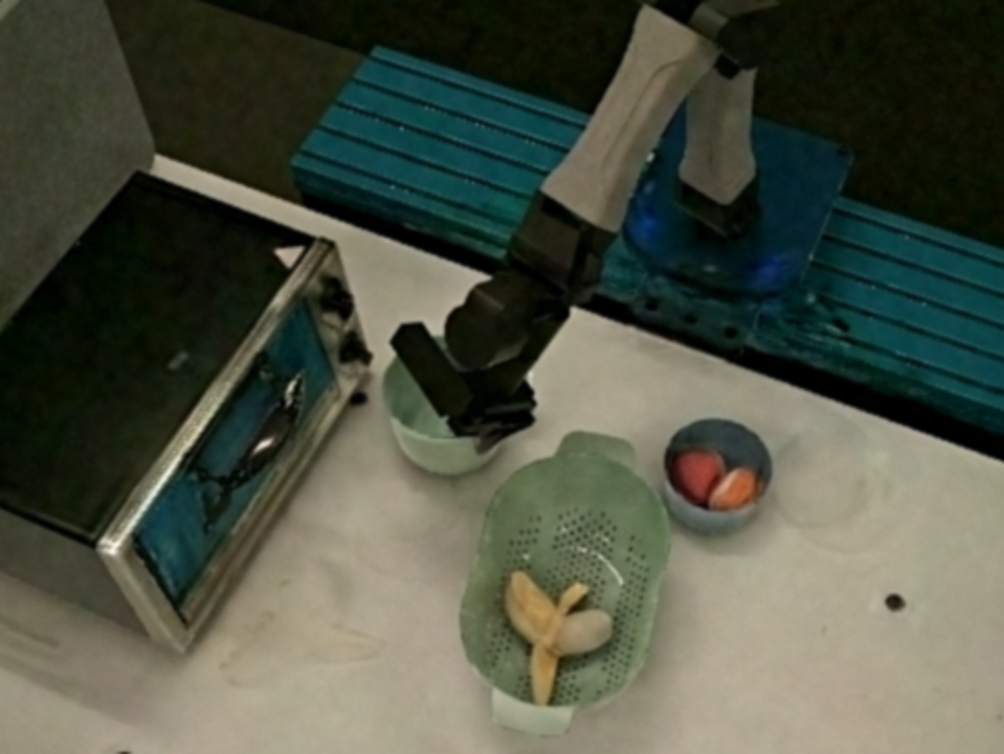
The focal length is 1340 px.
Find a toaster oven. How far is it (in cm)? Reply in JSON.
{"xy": [216, 414], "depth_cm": 119.0}
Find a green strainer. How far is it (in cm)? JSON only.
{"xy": [589, 458], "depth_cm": 131.3}
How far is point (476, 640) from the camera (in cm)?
127.5
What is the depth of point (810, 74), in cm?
258.4
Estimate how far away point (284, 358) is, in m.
1.271
